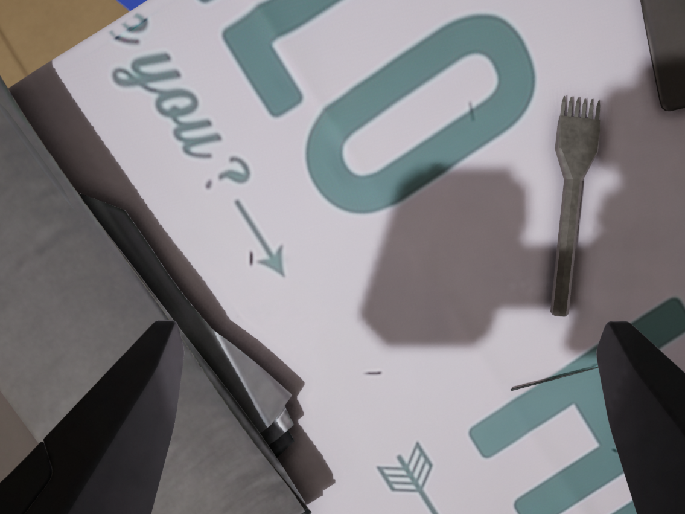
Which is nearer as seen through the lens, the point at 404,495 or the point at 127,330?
the point at 127,330

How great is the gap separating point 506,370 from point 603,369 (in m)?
0.14

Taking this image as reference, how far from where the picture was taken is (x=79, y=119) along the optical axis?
0.884 feet

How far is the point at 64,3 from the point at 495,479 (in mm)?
999

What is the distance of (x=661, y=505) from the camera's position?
0.11 m

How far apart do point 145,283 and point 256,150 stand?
0.07 metres

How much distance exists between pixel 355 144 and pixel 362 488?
0.14m

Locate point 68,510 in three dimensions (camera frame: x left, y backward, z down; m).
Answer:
(0.038, -0.093, 0.035)

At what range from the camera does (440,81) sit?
266 mm

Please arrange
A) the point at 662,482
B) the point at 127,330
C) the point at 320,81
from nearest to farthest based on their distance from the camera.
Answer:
the point at 662,482, the point at 127,330, the point at 320,81

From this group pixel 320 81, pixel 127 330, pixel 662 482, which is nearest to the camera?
pixel 662 482

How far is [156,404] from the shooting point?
0.12 m

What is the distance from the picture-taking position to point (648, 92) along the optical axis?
26.4 centimetres

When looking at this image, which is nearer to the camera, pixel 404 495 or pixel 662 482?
pixel 662 482

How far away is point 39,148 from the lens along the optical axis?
246mm

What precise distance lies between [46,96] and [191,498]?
0.556 ft

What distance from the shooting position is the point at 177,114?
0.881ft

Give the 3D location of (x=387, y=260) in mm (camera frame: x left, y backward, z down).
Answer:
(-19, -269, 1)

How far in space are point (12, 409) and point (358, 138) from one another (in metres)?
0.17

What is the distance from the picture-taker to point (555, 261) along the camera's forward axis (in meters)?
0.27

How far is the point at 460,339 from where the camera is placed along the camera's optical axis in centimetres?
26.9

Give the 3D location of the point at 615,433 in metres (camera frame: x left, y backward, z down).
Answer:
(-0.053, -0.126, 0.034)

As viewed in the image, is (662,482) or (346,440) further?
(346,440)
